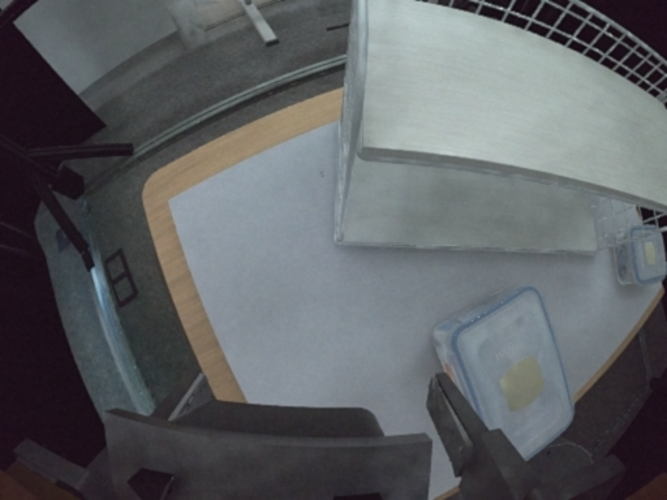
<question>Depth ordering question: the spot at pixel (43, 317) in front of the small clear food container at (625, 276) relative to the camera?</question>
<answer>no</answer>
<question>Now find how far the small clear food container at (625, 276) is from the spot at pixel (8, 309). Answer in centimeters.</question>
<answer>147.6 centimeters</answer>
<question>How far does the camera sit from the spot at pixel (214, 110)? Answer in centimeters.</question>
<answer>99.5 centimeters</answer>
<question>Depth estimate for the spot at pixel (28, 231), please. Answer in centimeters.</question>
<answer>80.5 centimeters</answer>
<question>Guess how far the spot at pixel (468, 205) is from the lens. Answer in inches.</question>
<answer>13.5 inches</answer>
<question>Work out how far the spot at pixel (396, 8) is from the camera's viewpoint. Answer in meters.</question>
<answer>0.173 meters</answer>
